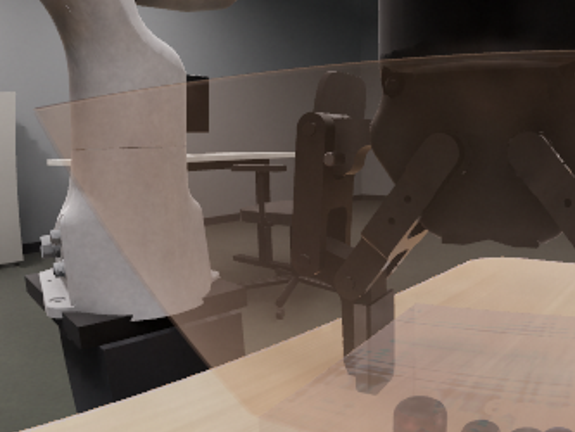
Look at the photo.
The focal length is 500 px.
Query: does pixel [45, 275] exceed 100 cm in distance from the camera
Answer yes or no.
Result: No
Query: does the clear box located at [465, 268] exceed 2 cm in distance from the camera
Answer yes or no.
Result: Yes
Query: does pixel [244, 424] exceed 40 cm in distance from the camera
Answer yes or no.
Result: No
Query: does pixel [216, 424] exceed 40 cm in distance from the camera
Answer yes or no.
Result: No
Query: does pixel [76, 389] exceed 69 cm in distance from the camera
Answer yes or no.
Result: No
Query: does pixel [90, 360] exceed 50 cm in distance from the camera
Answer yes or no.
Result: No
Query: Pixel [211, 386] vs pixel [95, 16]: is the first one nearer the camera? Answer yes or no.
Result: Yes
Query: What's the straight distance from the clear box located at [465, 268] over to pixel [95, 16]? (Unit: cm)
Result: About 40.3 cm
